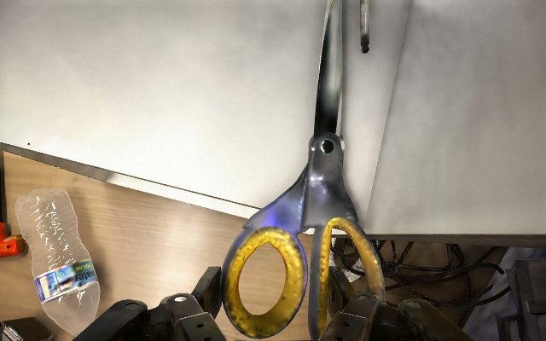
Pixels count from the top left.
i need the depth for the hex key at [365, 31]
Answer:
roughly 217 millimeters
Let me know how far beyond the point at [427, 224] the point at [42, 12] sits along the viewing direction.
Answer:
roughly 110 millimeters
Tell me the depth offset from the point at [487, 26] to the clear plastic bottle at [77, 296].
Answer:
roughly 334 millimeters
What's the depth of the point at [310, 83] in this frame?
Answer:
roughly 217 millimeters
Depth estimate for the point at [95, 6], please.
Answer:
roughly 228 millimeters
